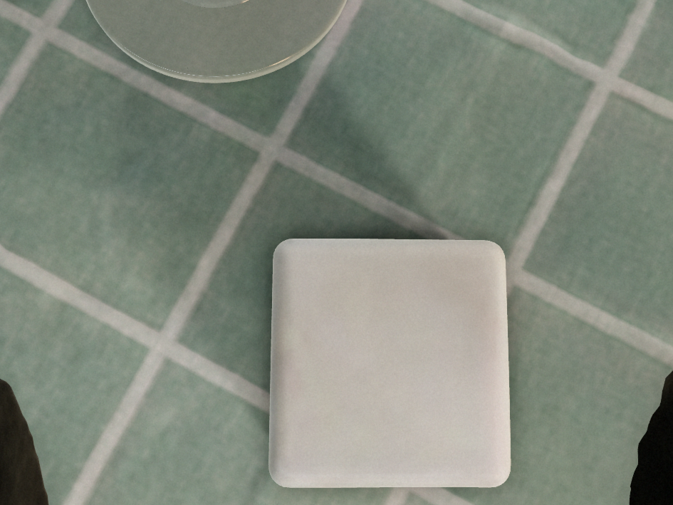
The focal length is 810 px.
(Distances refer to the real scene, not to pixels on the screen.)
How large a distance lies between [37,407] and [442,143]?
0.272 ft

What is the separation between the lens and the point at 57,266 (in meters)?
0.140

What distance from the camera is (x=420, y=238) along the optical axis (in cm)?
14.0

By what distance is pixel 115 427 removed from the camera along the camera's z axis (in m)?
0.136

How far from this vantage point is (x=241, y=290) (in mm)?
139

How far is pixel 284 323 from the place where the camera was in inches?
4.36

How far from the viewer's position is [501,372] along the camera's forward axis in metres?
0.110

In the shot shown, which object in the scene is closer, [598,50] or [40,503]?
[40,503]

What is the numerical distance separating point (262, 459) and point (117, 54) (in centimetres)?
7.6

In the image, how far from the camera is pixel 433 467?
108 mm

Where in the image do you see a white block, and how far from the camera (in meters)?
[347,330], 0.110 meters

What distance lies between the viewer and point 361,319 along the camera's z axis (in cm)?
11.0

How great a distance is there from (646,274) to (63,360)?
0.101 meters

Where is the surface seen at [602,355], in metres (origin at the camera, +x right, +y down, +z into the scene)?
(0.045, 0.017, 0.137)

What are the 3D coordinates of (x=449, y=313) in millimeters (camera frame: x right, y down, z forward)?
(15, 8, 111)

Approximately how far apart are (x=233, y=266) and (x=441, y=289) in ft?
0.142
